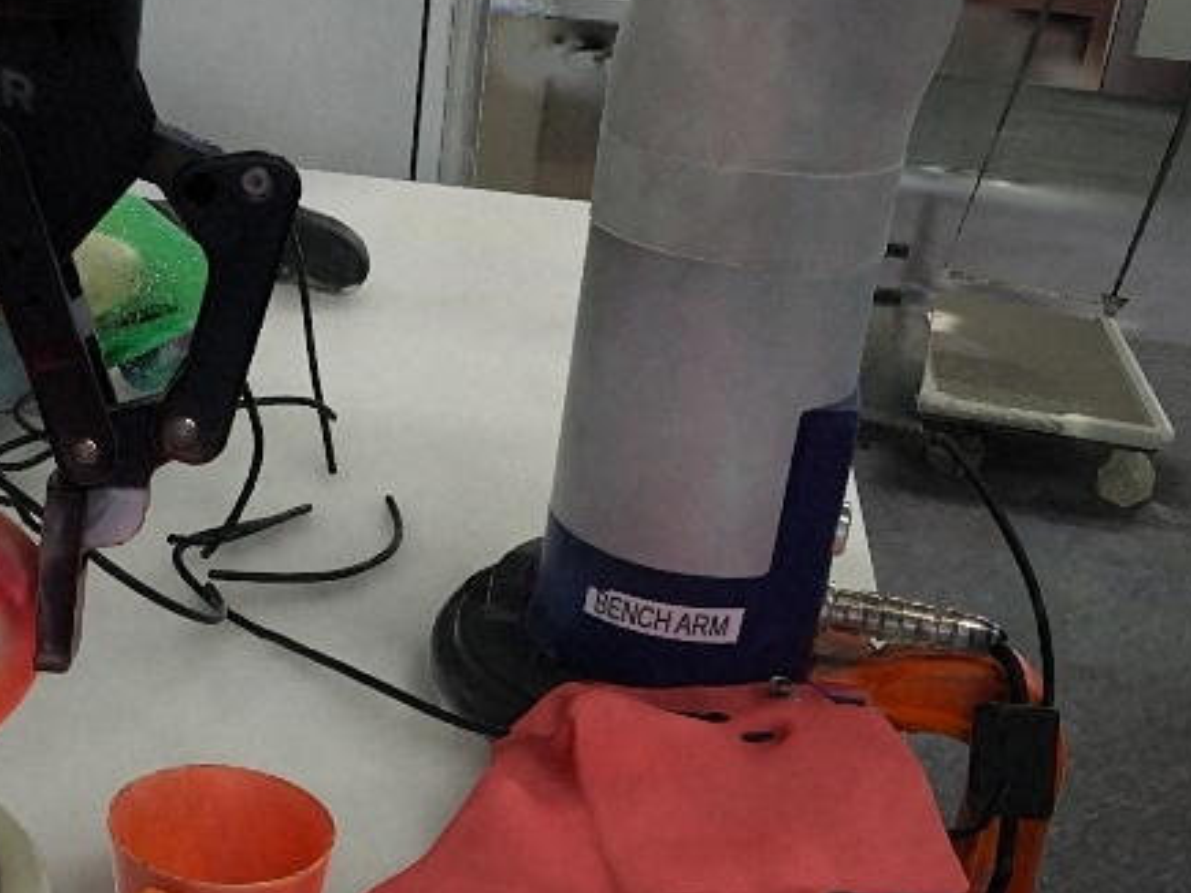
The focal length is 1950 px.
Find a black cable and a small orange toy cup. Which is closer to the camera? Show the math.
Black cable: pixel (4, 483), depth ≈ 63.8 cm
Small orange toy cup: pixel (184, 845), depth ≈ 53.4 cm
Comparison: 53.4 < 63.8
Closer: small orange toy cup
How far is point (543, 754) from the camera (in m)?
0.598
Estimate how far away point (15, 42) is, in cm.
35.2
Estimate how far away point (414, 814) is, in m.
0.595
